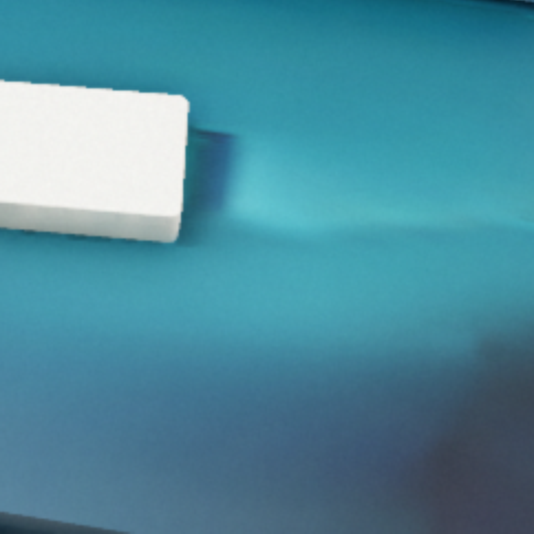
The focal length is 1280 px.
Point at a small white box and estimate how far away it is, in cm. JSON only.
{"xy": [60, 162], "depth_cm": 40.0}
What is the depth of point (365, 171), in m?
0.420
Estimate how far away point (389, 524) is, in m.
0.357
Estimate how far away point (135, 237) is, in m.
0.403
